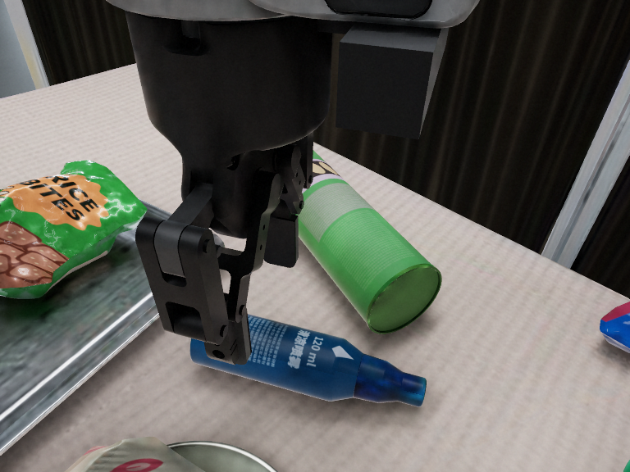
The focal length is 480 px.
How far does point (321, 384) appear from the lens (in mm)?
304

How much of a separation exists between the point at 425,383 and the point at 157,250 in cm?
20.7

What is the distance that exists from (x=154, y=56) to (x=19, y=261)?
0.878 ft

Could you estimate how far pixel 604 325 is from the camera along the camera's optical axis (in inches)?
13.85

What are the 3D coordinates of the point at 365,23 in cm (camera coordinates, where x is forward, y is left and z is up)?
(14.3, -1.5, 6.3)

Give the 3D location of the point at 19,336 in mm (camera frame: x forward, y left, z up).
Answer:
(355, 218, -74)

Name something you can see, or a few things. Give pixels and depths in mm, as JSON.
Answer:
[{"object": "green cylindrical can", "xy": [339, 220], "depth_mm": 380}]

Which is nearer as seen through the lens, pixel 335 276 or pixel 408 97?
pixel 408 97

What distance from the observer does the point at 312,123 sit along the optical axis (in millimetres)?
184

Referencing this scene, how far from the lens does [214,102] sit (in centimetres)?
16.2

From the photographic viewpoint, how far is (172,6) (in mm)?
138

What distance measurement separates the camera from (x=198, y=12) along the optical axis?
0.138 m

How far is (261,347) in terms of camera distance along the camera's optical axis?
1.024ft

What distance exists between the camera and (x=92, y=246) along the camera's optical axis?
391 mm

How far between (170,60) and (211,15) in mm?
26

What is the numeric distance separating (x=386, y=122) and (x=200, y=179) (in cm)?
8.0

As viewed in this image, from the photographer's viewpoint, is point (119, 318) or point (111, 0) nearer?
point (111, 0)

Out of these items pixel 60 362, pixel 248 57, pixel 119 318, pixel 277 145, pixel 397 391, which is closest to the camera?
pixel 248 57
